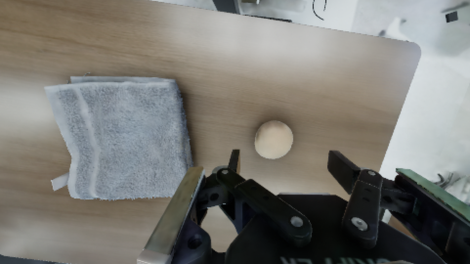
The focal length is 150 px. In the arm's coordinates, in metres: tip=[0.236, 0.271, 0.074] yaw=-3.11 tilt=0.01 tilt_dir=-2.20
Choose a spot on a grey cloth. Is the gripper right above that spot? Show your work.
Grey cloth: at (148, 154)
Where the gripper would land: (277, 143)
Error right in the picture ≈ -0.178 m
Error up in the picture ≈ -0.024 m
Picture right, in the arm's axes = (cos(yaw), sin(yaw)) = (cos(-3.11), sin(-3.11)) = (-1.000, -0.032)
Picture up, in the arm's axes = (-sin(yaw), cos(yaw)) = (0.032, -1.000)
Move = error right · picture right + error up · picture up = -0.178 · (-1.000, -0.032) + (-0.024) · (0.032, -1.000) = (0.177, 0.030) m
New position = tip + move = (0.236, 0.271) + (0.177, 0.030) = (0.413, 0.301) m
Distance to move = √(0.177² + 0.030²) = 0.180 m
Lined up (within 0.02 m)? 0.180 ≥ 0.02, so no
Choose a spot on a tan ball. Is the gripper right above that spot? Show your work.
Tan ball: at (266, 138)
Where the gripper would land: (277, 143)
Error right in the picture ≈ -0.014 m
Error up in the picture ≈ 0.005 m
Picture right, in the arm's axes = (cos(yaw), sin(yaw)) = (cos(-3.11), sin(-3.11)) = (-1.000, -0.032)
Picture up, in the arm's axes = (-sin(yaw), cos(yaw)) = (0.032, -1.000)
Move = error right · picture right + error up · picture up = -0.014 · (-1.000, -0.032) + 0.005 · (0.032, -1.000) = (0.014, -0.005) m
New position = tip + move = (0.236, 0.271) + (0.014, -0.005) = (0.250, 0.266) m
Distance to move = √(0.014² + (-0.005)²) = 0.015 m
Lined up (within 0.02 m)? 0.015 < 0.02, so yes
